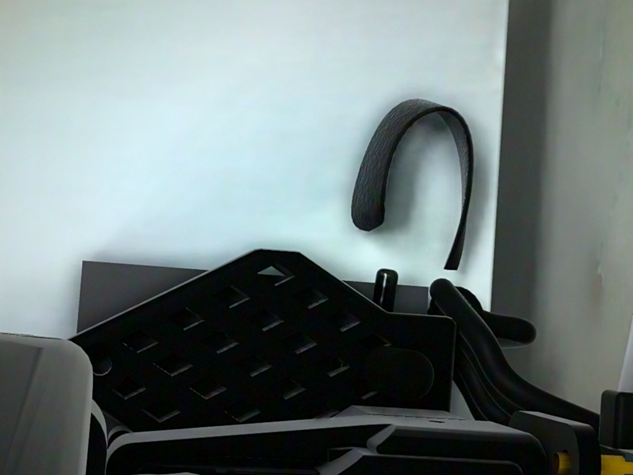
- Which is the more distant of pixel (488,338) and pixel (171,455)?
- Pixel (488,338)
- depth of pixel (281,33)
- 308 mm
- camera to pixel (613,147) distance pls
- 318 mm
- Camera-to-pixel (257,160) range?
- 306 mm
- Let me know the depth of pixel (355,13).
- 311 mm
- Guess how far pixel (452,178) is from the lens.
- 313 mm
